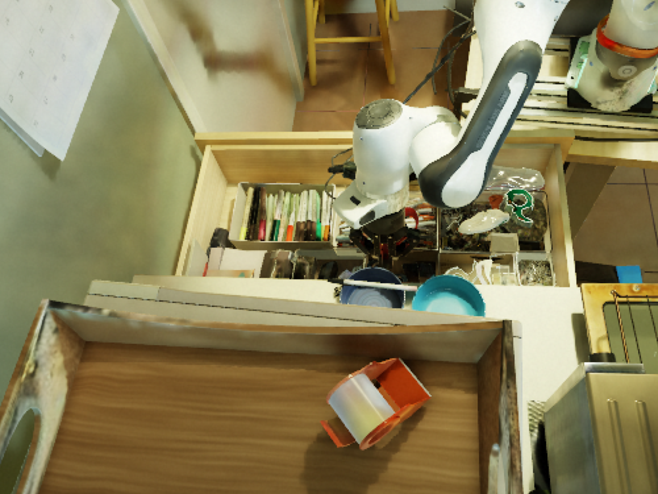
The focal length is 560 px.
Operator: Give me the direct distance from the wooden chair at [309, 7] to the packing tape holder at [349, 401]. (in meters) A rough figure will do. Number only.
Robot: 1.94
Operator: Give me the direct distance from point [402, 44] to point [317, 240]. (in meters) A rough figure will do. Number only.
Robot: 1.62
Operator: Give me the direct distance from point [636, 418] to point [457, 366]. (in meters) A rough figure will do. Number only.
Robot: 0.20
